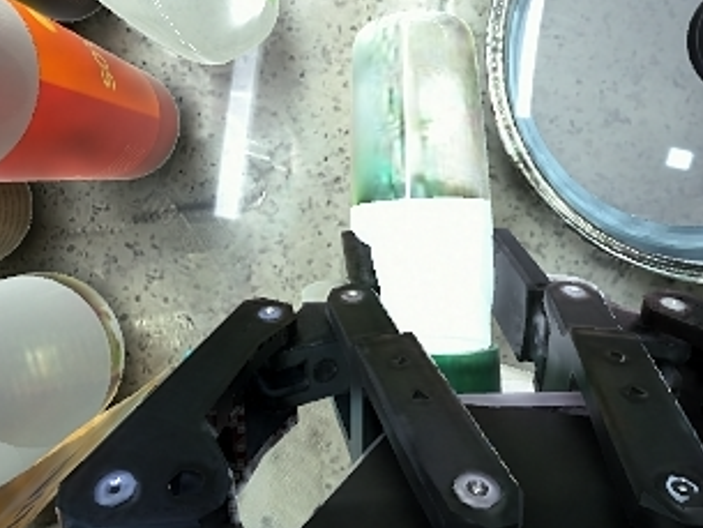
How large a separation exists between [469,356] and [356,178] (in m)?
0.057

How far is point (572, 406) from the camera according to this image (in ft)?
0.351

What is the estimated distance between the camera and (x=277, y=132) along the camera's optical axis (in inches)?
10.49

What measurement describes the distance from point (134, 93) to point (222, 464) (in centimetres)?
17.1

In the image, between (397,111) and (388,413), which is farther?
(397,111)

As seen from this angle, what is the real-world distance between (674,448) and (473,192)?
0.085 m

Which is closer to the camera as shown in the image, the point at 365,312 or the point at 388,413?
the point at 388,413

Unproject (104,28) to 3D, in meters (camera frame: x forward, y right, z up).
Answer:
(0.260, -0.126, 0.121)

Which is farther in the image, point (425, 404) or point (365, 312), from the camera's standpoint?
point (365, 312)

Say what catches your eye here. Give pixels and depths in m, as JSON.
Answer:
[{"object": "spice jar", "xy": [425, 68], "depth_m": 0.150}]

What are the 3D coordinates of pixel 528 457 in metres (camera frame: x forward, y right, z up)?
(0.090, 0.026, -0.027)

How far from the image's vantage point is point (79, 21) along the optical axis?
0.260 meters

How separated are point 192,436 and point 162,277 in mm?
204

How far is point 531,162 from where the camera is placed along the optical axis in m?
0.243

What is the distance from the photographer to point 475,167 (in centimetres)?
15.5

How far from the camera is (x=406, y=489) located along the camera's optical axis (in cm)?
8.4

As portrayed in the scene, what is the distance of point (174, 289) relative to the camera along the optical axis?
27.9 cm

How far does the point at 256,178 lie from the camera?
270mm
